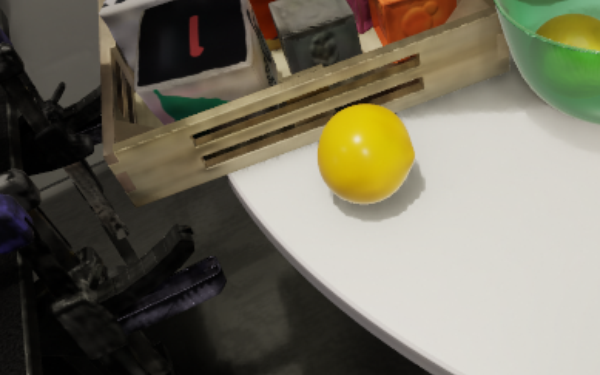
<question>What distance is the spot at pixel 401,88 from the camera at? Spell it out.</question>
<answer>forty-six centimetres</answer>
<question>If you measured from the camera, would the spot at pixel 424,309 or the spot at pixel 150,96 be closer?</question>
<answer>the spot at pixel 424,309</answer>
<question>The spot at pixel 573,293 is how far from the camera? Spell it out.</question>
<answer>thirty-three centimetres</answer>
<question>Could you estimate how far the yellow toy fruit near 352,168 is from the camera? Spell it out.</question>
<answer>thirty-six centimetres</answer>
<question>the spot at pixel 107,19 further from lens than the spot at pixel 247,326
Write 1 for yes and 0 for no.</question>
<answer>0</answer>
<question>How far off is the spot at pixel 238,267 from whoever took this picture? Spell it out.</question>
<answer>one hundred thirty-five centimetres</answer>
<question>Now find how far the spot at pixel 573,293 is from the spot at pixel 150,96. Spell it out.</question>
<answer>twenty-eight centimetres</answer>
